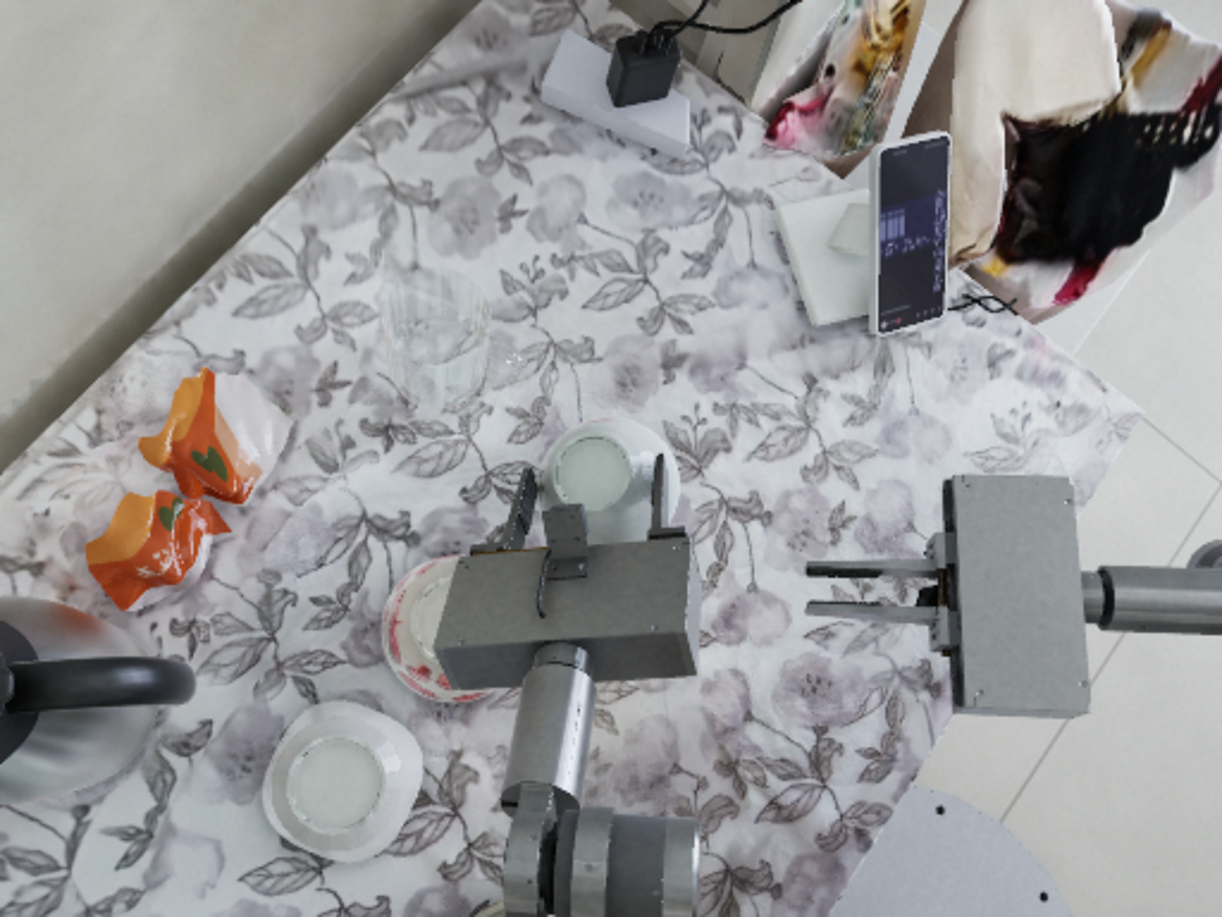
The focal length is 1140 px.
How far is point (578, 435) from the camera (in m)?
0.86
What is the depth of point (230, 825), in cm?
84.3
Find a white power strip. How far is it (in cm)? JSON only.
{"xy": [621, 94], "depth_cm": 96.7}
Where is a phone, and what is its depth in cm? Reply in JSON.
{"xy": [903, 194], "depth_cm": 93.9}
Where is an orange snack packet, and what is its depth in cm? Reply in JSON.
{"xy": [127, 559], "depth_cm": 84.1}
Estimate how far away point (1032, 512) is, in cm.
80.0
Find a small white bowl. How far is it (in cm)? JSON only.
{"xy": [359, 789], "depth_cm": 80.4}
